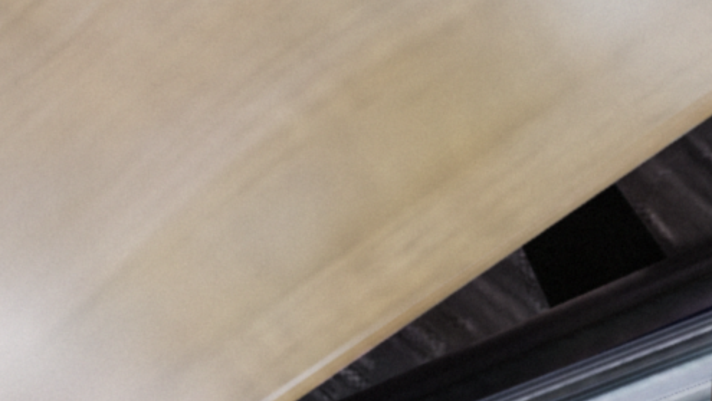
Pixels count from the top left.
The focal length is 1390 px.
Q: What's the range from the camera to the point at 117,289? Round it.
A: Depth: 0.33 m.
Q: What's the range from the camera to the point at 135,332? Round it.
A: Depth: 0.33 m.
Q: What's the range from the camera to the point at 354,187? Round it.
A: Depth: 0.32 m.
